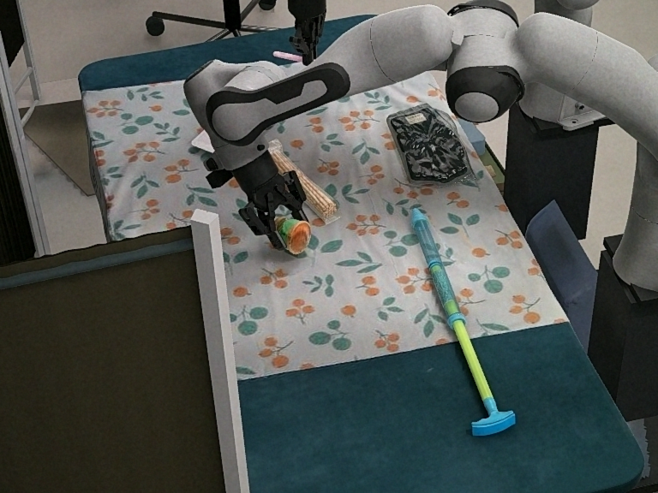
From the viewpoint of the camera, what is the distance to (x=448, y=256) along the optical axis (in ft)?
8.14

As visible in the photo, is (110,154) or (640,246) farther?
(110,154)

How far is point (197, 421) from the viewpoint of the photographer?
1.62 metres

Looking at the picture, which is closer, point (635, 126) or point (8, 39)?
point (635, 126)

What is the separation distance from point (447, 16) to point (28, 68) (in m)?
2.13

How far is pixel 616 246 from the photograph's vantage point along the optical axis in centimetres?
246.4

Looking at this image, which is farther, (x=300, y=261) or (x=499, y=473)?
(x=300, y=261)

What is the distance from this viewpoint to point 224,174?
244.9 centimetres

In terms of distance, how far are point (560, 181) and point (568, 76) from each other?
75.2 centimetres

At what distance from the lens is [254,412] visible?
87.46 inches

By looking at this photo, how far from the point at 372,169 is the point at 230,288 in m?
0.41

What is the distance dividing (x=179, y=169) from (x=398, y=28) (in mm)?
708

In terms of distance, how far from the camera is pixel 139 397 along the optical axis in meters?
1.57

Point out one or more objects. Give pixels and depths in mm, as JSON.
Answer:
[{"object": "long plastic toy tube", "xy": [447, 295], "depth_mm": 2364}]

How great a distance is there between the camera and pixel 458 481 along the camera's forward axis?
6.904 feet

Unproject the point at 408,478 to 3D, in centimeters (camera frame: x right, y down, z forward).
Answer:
(12.1, 35.4, 211.1)

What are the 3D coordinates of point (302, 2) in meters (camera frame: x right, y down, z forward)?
(-0.052, -0.466, 2.652)

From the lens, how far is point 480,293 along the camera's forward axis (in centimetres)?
240.7
